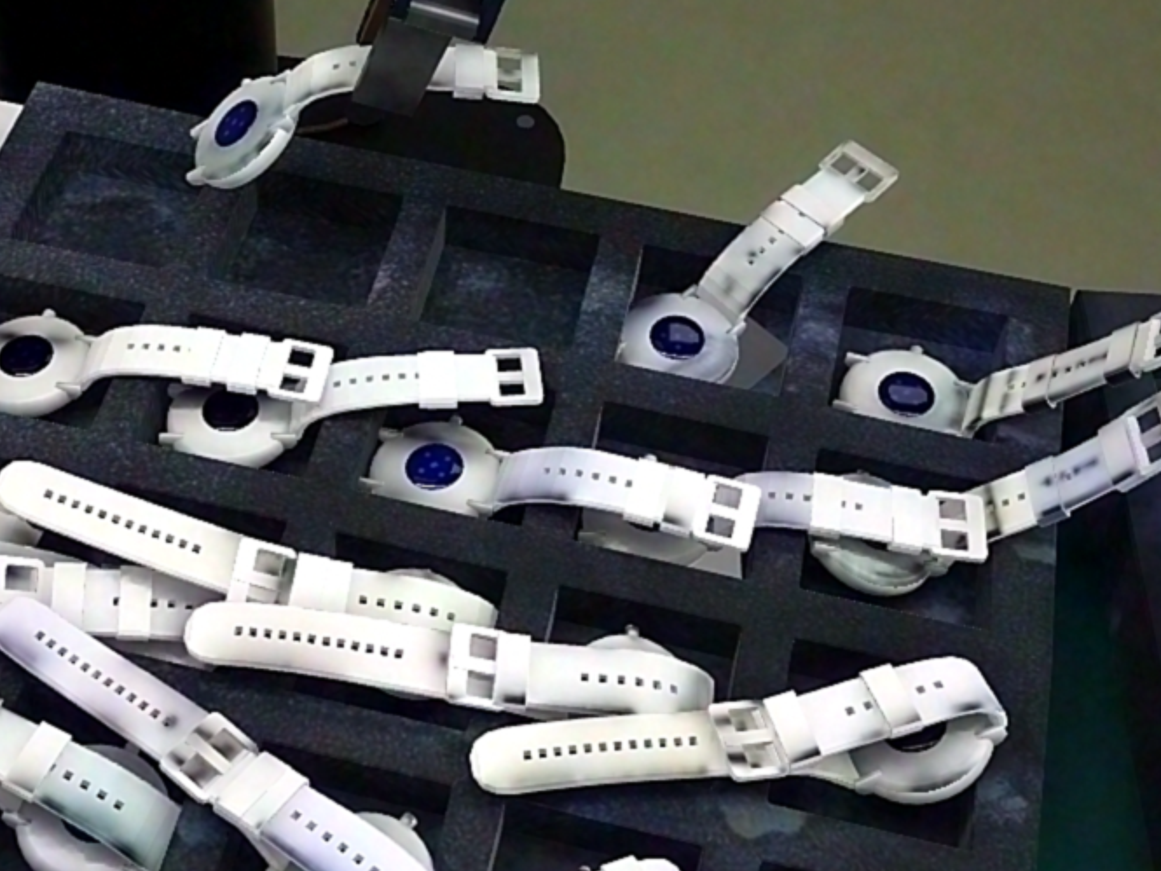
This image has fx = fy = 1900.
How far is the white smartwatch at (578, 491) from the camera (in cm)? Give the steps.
Real size ≈ 13.1 cm
Opposite edges: (380, 447), (752, 531)
Size in pixels = √((752 − 380)² + (531 − 447)²) = 381 px
Distance = focal length × real size / size in pixels = 1900 × 13.1 / 381 = 65.3 cm
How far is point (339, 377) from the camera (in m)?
0.66
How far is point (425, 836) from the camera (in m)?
0.57
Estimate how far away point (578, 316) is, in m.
0.68
